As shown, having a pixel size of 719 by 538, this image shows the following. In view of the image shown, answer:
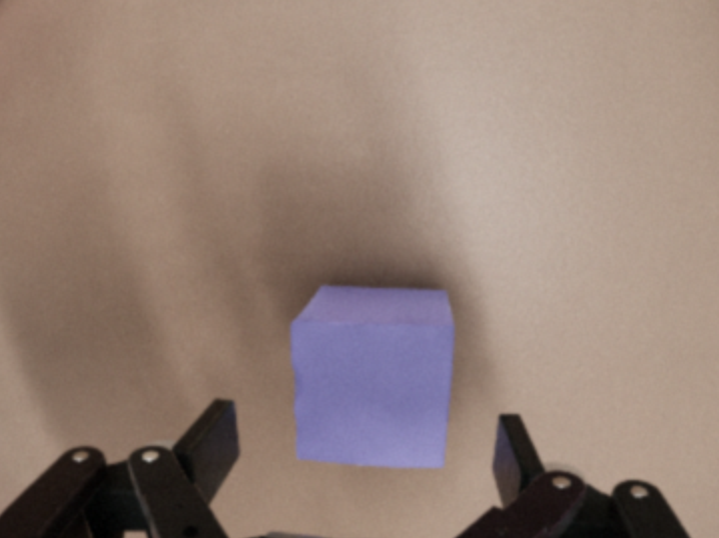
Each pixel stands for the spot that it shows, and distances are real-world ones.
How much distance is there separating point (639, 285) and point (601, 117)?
0.086 m

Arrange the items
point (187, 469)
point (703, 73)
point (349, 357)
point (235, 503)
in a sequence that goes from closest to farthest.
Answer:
point (187, 469) < point (349, 357) < point (703, 73) < point (235, 503)

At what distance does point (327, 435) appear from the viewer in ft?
0.587

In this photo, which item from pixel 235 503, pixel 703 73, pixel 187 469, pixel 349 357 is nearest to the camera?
pixel 187 469

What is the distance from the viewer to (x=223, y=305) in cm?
24.1

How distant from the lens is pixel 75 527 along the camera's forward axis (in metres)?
0.088

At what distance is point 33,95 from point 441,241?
0.824 ft

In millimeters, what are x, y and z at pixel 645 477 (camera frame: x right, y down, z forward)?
(165, 123, 233)

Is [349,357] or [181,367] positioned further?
[181,367]

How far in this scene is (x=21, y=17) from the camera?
22.8 cm

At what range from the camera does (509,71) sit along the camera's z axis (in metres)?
0.207

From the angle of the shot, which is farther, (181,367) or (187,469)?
(181,367)

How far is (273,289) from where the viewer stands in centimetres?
23.6

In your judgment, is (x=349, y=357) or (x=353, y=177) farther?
(x=353, y=177)

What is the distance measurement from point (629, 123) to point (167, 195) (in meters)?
0.233

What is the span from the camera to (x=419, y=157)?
21.9 centimetres

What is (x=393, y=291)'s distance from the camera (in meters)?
0.223

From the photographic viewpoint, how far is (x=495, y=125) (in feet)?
0.696

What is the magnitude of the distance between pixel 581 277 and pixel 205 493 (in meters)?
0.189

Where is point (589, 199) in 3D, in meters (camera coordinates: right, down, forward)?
(0.109, -0.034, 0.213)

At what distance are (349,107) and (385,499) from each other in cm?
20.6

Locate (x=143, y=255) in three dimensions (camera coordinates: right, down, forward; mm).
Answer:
(-115, -8, 241)

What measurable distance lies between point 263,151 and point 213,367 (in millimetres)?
114
